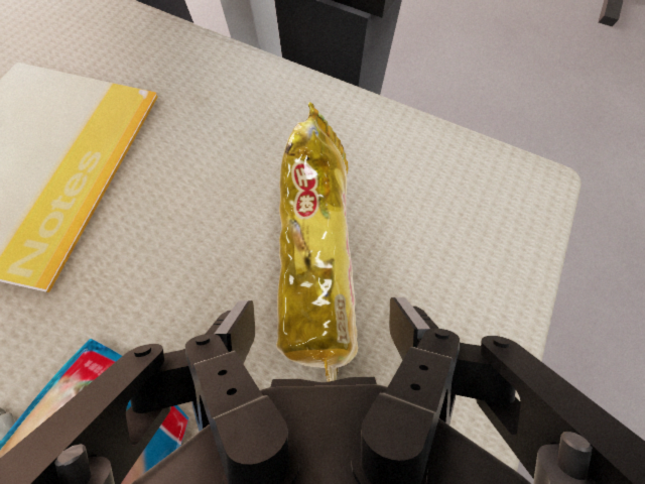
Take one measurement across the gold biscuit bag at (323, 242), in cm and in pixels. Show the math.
Physical size ≈ 4.6 cm
Edges: (279, 242), (348, 242)
Size in the image = 348 - 279 = 69 px
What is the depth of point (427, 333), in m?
0.11
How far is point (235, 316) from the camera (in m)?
0.13
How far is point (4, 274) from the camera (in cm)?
22.1
